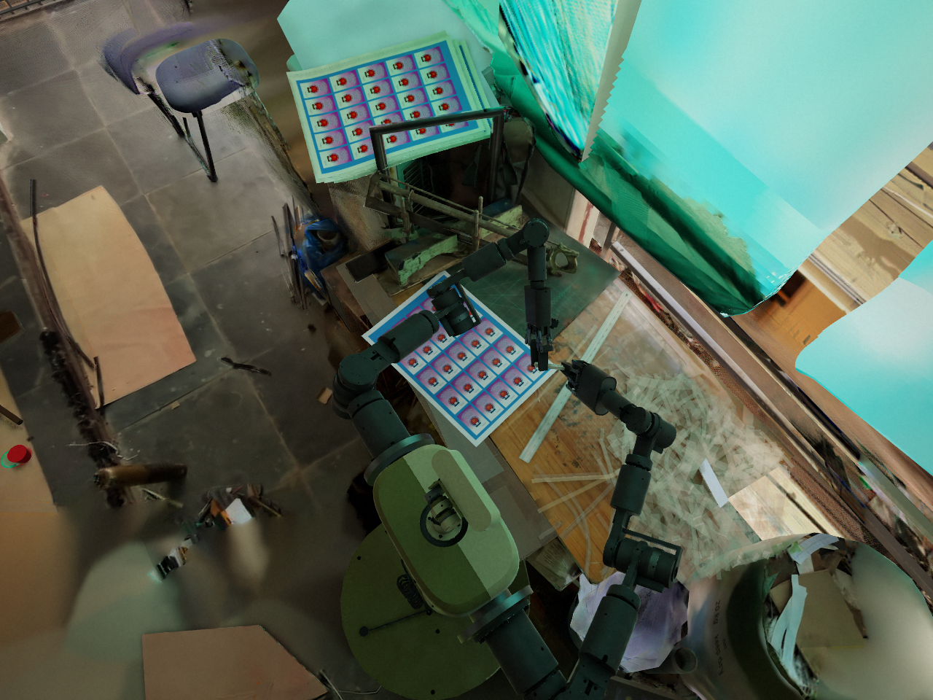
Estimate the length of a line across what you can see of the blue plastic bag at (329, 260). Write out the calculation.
Physical size ≈ 20.4 cm
Endpoints: (309, 270), (351, 250)
Apparent size = sqrt((351 - 309)^2 + (270 - 250)^2) = 47 px
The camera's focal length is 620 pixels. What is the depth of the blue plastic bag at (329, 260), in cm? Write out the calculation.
Distance = focal length * physical size / apparent size = 620 * 20.4 / 47 = 269.1 cm
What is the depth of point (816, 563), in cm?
154.9
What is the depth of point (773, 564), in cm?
157.0
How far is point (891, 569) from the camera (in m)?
1.555
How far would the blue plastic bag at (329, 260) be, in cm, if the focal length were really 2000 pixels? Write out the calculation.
Distance = focal length * physical size / apparent size = 2000 * 20.4 / 47 = 868.1 cm
